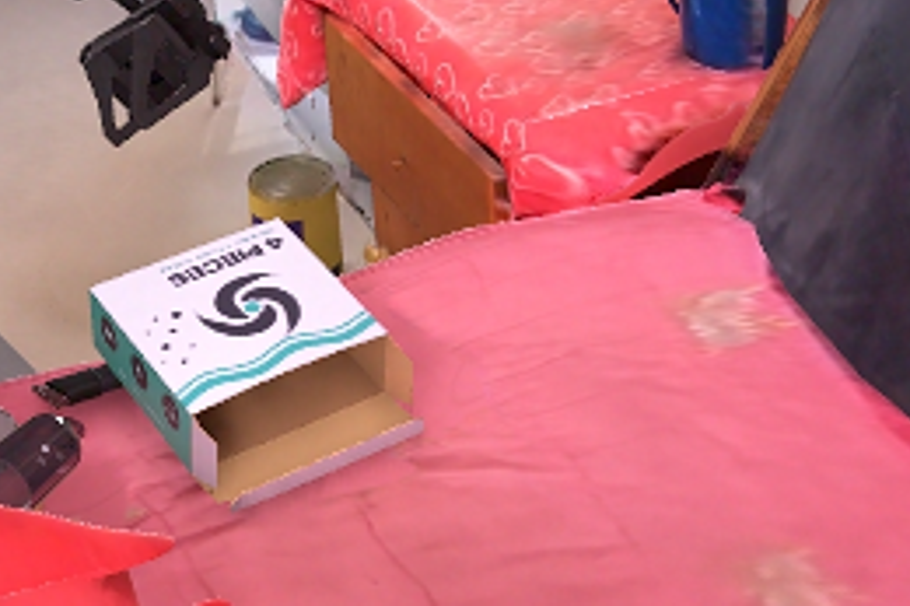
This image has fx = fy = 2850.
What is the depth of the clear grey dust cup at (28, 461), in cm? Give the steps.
Physical span: about 4.9 cm
Endpoints: (5, 438), (55, 488)
Span in pixels = sqrt((55 - 5)^2 + (488 - 438)^2) = 71 px
Depth = focal length * physical span / span in pixels = 2850 * 4.9 / 71 = 196.7 cm
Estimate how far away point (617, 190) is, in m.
2.231
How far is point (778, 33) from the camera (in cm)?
224.4
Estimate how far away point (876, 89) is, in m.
2.100
